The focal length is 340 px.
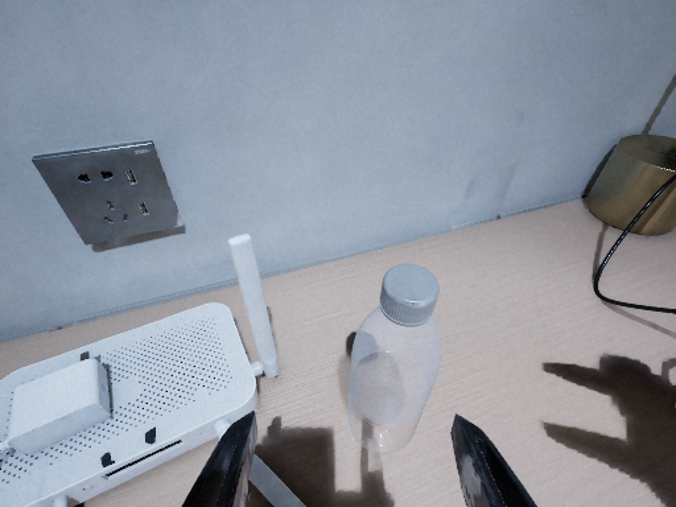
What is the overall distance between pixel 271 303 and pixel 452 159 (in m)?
0.280

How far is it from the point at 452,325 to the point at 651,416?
0.183m

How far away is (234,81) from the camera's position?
28.3cm

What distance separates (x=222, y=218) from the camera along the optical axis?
36.2 centimetres

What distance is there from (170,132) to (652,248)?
2.016 ft

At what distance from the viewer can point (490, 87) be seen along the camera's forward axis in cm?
37.4

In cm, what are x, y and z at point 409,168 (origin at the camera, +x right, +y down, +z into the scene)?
(8.5, -10.1, 40.7)

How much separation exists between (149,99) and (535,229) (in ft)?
1.662

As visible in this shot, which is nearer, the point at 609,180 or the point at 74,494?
the point at 74,494

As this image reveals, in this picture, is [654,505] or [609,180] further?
[609,180]

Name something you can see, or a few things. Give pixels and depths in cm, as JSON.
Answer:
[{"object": "white adapter", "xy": [78, 396], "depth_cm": 25.1}, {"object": "clear water bottle", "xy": [386, 383], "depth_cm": 20.1}]

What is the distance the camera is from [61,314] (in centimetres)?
36.9

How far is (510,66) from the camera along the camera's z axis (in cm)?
36.6

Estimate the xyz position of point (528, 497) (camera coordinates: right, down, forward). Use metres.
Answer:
(0.047, 0.060, 0.085)

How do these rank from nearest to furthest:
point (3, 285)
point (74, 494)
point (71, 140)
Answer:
point (74, 494) → point (71, 140) → point (3, 285)

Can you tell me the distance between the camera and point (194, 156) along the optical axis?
31.1 centimetres

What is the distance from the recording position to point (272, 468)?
0.906ft

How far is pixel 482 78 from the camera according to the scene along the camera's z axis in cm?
36.3
